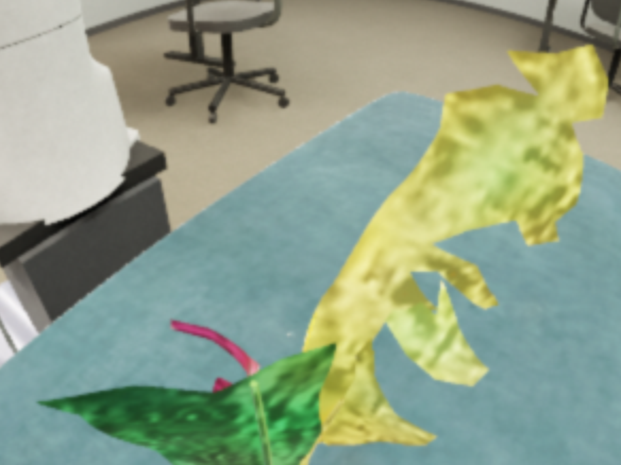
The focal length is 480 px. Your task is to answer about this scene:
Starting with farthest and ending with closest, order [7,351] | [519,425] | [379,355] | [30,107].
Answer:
1. [7,351]
2. [30,107]
3. [379,355]
4. [519,425]

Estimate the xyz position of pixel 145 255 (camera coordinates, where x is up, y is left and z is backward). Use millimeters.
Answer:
(-15, 115, -319)

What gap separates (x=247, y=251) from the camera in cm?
32.3

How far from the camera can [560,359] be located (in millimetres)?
252

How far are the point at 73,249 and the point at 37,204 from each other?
0.049m

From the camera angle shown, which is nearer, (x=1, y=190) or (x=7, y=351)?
(x=1, y=190)

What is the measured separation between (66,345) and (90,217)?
135mm

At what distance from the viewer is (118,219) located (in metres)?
0.380

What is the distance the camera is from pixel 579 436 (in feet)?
0.692

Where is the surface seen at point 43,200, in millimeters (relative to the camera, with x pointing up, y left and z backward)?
(29, 202, -325)

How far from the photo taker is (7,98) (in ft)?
0.919

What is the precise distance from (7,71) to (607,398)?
43.4 centimetres

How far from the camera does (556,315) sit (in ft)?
0.921

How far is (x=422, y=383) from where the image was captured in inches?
9.48

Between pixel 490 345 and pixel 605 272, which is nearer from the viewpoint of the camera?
pixel 490 345

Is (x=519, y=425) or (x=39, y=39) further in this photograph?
(x=39, y=39)

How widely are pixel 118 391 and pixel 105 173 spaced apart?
0.327 m

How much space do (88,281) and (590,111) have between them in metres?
0.388

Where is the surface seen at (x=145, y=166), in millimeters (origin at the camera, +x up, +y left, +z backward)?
(59, 142, -395)

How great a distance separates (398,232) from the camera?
0.313ft

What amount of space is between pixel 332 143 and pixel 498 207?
14.39 inches

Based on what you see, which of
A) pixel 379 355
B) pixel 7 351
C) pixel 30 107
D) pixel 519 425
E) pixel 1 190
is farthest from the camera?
pixel 7 351

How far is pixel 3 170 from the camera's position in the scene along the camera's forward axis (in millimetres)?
306
